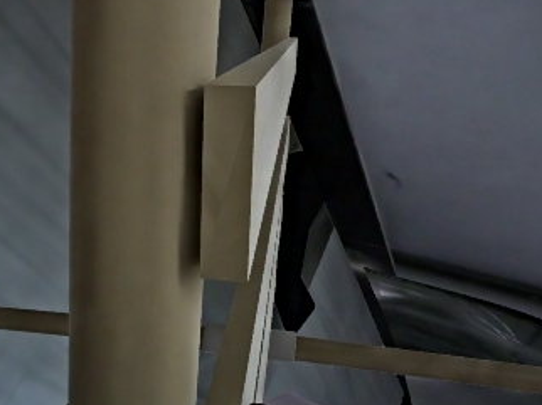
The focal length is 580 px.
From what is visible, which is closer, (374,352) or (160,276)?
(160,276)

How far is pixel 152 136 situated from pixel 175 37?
0.036 feet

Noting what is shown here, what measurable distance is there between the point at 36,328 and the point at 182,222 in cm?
42.3

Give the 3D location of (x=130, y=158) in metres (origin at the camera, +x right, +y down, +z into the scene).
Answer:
(-0.016, -0.005, 0.063)

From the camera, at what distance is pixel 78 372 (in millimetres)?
73

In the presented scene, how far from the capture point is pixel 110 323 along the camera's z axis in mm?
69

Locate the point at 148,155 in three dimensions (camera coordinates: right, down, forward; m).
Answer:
(-0.014, -0.005, 0.063)

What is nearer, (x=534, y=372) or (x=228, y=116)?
(x=228, y=116)

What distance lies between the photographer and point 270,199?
0.205 m

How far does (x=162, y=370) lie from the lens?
7.2 cm

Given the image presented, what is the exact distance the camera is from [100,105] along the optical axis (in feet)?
0.202

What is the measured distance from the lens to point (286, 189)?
3.406 ft

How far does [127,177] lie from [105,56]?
1.3cm

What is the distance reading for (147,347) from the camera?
0.229 ft

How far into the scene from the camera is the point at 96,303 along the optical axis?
0.068 m

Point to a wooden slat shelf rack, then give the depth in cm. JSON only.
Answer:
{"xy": [148, 199], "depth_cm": 6.4}

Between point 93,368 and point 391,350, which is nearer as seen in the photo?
point 93,368
